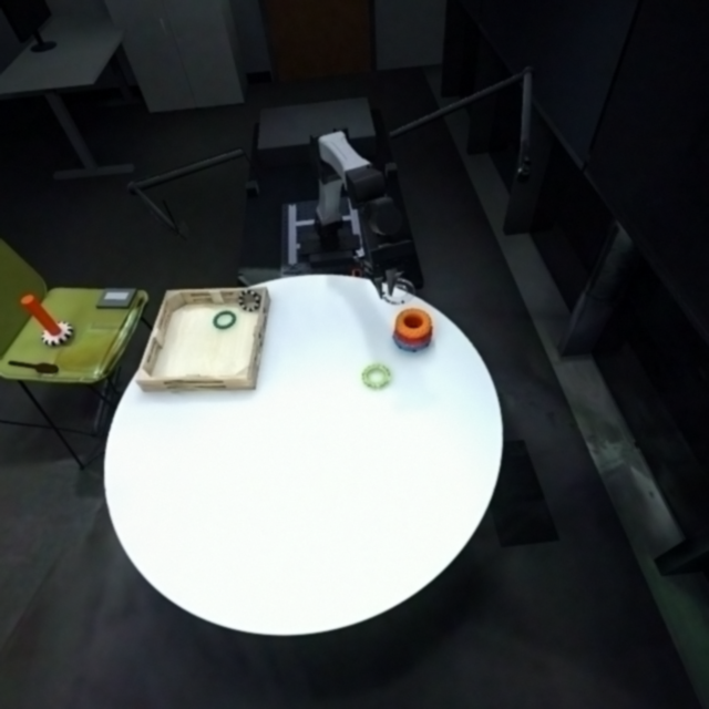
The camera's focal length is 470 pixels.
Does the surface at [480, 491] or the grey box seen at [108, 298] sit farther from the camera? grey box seen at [108, 298]
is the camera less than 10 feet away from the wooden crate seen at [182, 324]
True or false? true
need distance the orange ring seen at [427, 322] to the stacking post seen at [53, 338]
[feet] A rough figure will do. 4
